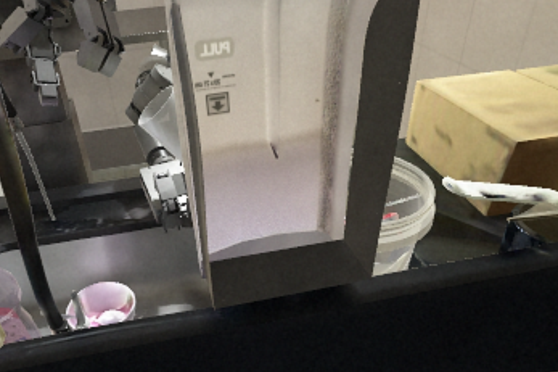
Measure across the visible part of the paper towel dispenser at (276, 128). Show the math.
True size ≈ 18.1 cm
Edges: (178, 128), (400, 128)
Size in the image = 400 - 178 = 222 px
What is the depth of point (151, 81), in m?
0.844
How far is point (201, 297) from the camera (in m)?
0.933
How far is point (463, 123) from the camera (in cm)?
80.6
